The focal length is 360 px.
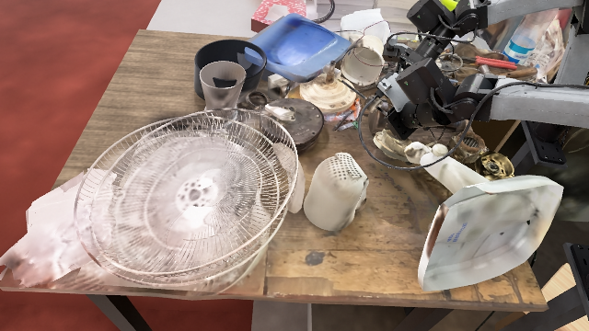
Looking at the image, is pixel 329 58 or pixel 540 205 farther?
pixel 329 58

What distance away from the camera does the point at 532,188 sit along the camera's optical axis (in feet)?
2.323

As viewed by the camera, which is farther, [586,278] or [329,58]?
[329,58]

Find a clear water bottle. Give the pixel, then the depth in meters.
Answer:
[518, 42], 1.208 meters

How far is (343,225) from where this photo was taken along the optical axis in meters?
0.824

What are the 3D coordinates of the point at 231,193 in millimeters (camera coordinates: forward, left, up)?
(810, 141, -63)

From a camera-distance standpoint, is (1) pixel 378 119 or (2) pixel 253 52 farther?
(2) pixel 253 52

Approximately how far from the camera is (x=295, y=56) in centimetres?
110.5

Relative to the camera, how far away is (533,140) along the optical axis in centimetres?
104.5

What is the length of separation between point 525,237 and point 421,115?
1.139 ft

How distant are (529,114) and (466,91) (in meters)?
0.104

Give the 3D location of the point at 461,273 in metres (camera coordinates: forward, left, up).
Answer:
(0.751, -0.346, -0.224)

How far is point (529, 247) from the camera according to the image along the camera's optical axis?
0.749 meters

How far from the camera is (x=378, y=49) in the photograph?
1100 millimetres

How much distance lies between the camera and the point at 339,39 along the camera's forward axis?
1.181 meters

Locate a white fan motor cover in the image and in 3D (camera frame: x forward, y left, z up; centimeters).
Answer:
(340, 184), at (73.5, -9.4, -3.8)

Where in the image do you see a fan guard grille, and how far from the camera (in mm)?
[219, 185], 831 mm

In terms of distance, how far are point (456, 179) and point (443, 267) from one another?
186 mm

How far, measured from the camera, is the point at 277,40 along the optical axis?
115.2cm

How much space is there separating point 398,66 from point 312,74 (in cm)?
26.0
